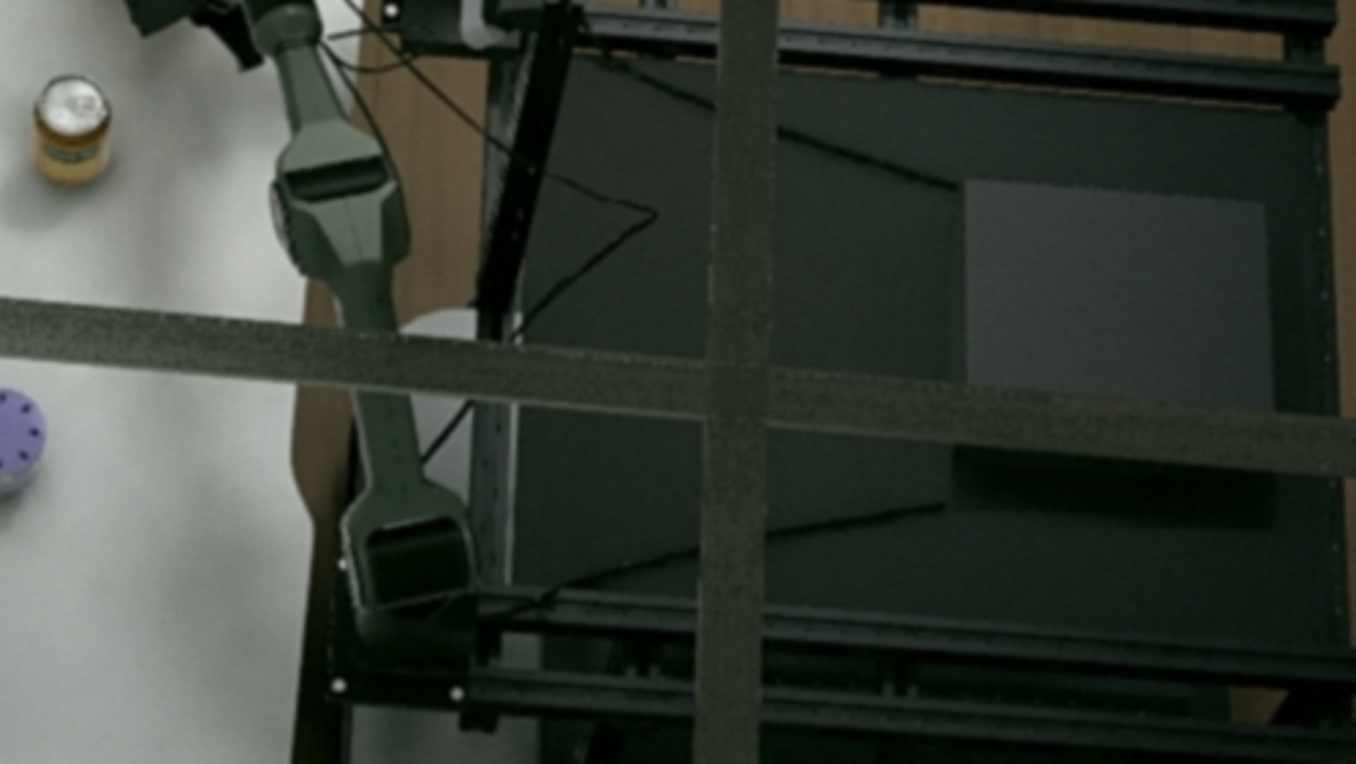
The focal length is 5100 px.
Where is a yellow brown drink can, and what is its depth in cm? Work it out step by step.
Location: (58, 156)
Endpoints: (33, 130), (108, 130)
Size in pixels = 108 - 33 = 75 px
Physical size ~ 6.2 cm
Depth = focal length * physical size / size in pixels = 5100 * 6.2 / 75 = 421.6 cm
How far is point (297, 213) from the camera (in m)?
3.933
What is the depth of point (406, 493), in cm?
392.2
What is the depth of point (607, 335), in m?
4.249
